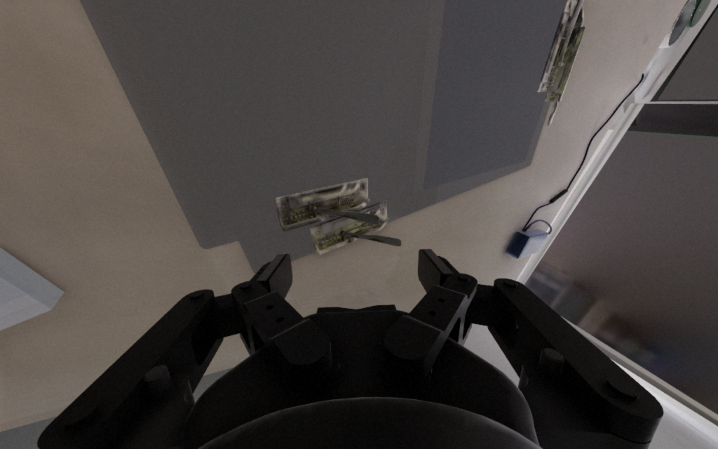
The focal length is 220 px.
(1) Quick check: how far is point (527, 226) from point (123, 96)?
A) 33 cm
B) 66 cm
Solution: B)
(2) Quick check: how far is the dark blue cable at (559, 194) from the blue box at (526, 240)?
A) 8 cm
B) 16 cm
Solution: B)
(3) Quick check: how far is point (464, 364) from the grey folder at (288, 243)?
A) 38 cm
B) 20 cm
Solution: B)
